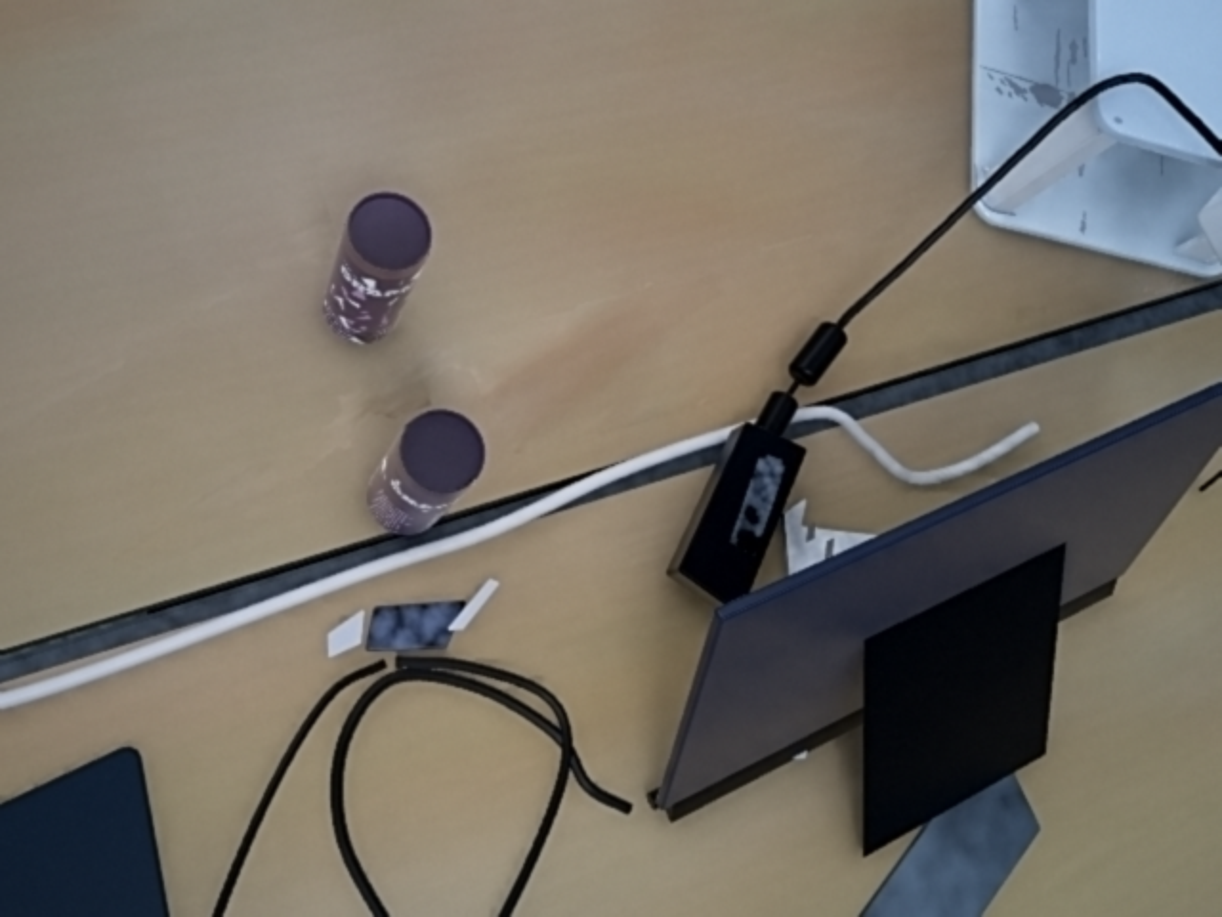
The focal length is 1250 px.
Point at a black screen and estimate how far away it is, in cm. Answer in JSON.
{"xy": [883, 658], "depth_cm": 74.4}
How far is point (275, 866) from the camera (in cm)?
71.9
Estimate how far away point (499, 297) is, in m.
0.841
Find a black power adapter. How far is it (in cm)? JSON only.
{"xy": [732, 509], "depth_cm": 82.3}
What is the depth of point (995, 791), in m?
0.867
